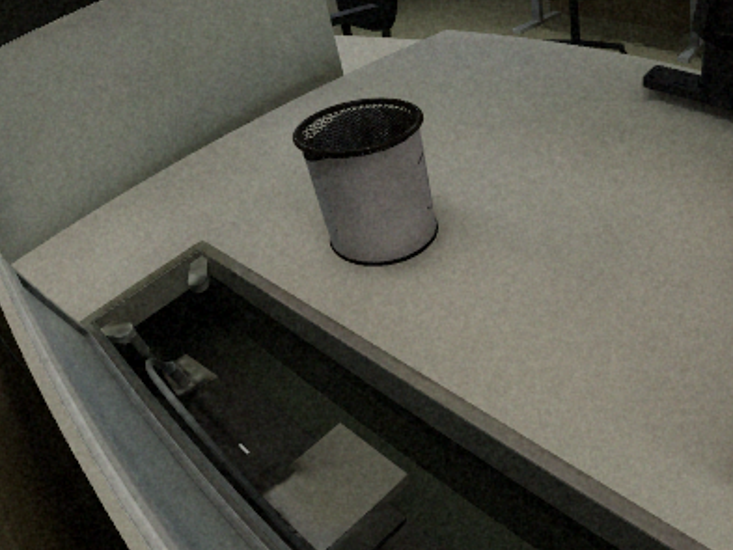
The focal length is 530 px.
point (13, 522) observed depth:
20.2 cm
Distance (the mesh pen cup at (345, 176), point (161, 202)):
28.6 cm
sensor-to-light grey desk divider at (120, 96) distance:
53.8 cm
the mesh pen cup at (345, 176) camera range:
34.4 cm
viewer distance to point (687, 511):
20.7 cm
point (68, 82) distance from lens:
48.8 cm
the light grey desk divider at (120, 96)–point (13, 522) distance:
48.4 cm
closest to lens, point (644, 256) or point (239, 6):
point (644, 256)
